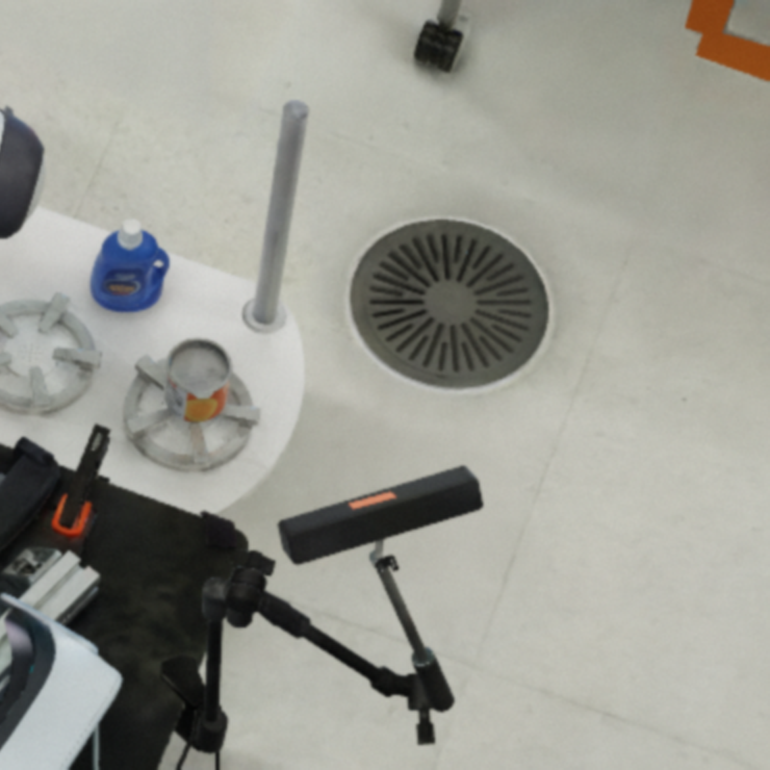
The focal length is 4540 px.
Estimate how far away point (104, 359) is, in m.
4.59
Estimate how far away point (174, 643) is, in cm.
407.0
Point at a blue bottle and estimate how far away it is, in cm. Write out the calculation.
Pixel: (118, 289)
Opposite edges: (92, 270), (167, 270)
Span in pixels = 167 − 92 = 75 px
True span ≈ 7.7 cm
Depth = focal length × true span ÷ span in pixels = 4540 × 7.7 ÷ 75 = 466.1 cm
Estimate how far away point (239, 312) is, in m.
4.63
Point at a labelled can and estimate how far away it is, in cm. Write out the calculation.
Pixel: (205, 412)
Opposite edges: (164, 394), (224, 404)
Span in pixels = √((224 − 164)² + (404 − 394)²) = 61 px
True span ≈ 6.1 cm
Depth = focal length × true span ÷ span in pixels = 4540 × 6.1 ÷ 61 = 454.0 cm
